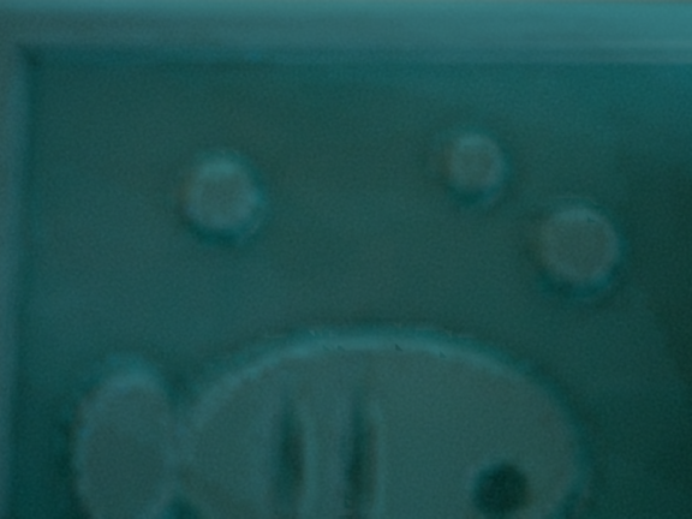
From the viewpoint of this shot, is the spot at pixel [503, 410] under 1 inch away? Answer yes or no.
No.
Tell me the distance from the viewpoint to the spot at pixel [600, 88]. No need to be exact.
Approximately 3 inches.
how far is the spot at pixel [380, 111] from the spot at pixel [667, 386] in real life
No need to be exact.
Approximately 1 inch.
